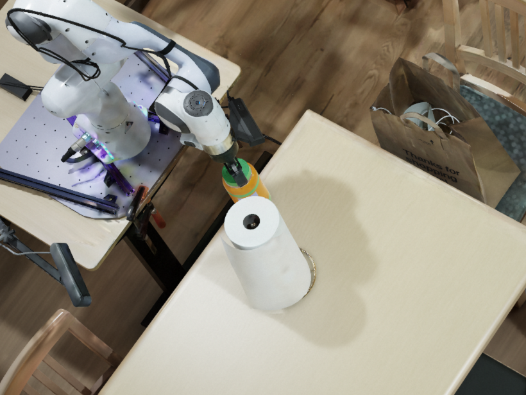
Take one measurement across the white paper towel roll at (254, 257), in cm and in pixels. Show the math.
Actual size ≈ 16.4 cm
Endpoints: (233, 268), (293, 239)
Size in pixels = √((293 − 233)² + (268 − 239)²) = 67 px
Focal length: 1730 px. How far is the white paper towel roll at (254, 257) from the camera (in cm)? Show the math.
Distance from the camera = focal length × actual size / size in pixels = 1730 × 16.4 / 67 = 423.5 cm
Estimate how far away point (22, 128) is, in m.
4.78
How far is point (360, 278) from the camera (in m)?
4.30
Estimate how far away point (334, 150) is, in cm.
448.5
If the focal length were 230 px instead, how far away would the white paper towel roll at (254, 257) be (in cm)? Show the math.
Distance from the camera = focal length × actual size / size in pixels = 230 × 16.4 / 67 = 56.3 cm
